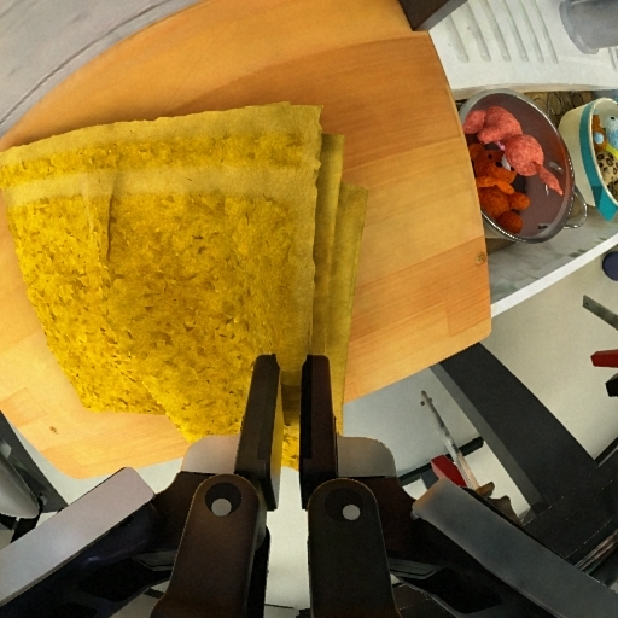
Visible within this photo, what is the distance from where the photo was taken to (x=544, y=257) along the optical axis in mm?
217

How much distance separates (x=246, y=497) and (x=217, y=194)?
9.5cm

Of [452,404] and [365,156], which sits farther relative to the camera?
[452,404]

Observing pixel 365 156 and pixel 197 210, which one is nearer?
pixel 197 210

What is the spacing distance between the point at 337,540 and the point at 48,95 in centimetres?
20.5

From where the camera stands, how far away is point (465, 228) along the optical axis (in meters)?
0.155

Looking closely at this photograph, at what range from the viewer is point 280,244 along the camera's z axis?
0.084 metres

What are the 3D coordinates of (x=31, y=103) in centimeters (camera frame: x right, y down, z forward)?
(-14.1, -10.5, 8.4)

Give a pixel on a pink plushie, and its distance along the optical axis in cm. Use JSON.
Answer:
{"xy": [516, 151], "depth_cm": 16.9}

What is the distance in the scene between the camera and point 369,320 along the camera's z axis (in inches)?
6.74

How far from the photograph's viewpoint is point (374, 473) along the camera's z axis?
0.173ft

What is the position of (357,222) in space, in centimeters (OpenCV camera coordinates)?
(1.4, -2.5, 8.7)

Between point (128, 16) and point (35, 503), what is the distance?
826 millimetres

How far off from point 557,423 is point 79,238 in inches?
18.89

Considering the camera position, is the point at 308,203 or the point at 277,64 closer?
the point at 308,203

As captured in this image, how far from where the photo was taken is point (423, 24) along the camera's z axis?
9.5 cm

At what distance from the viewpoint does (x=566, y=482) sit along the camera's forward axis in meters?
0.211

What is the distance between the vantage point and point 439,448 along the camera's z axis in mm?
1212
